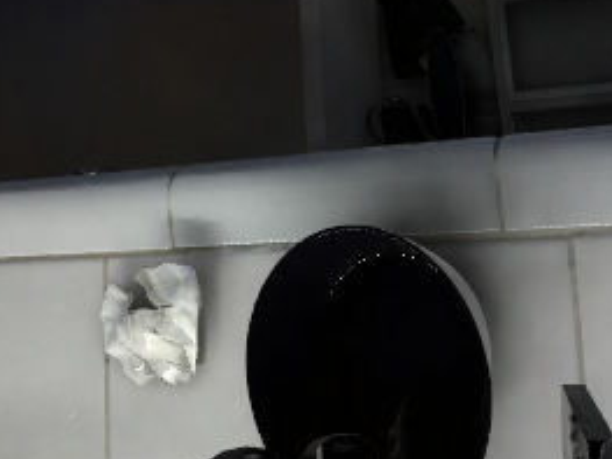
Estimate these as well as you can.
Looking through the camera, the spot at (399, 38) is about 0.390m away.
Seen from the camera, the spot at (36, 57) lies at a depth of 1.729m.
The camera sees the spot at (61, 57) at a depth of 1.686m.
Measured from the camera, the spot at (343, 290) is 0.245m away.
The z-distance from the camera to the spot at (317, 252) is 0.224m.
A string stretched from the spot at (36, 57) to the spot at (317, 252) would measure 1.715m.
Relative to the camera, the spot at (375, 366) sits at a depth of 0.240m.
